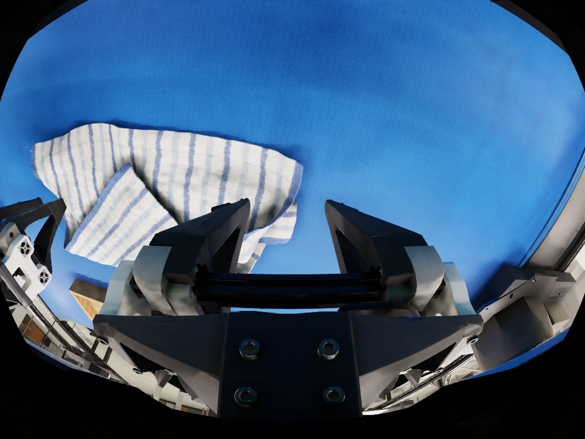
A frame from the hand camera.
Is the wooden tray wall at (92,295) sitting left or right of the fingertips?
left
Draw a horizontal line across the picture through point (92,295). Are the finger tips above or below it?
above
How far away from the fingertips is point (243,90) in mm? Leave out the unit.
85
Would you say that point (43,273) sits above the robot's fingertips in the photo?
no
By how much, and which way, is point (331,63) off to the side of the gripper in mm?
right 28
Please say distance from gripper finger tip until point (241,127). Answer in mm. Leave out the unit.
65
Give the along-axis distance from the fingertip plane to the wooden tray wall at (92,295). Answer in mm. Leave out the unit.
18
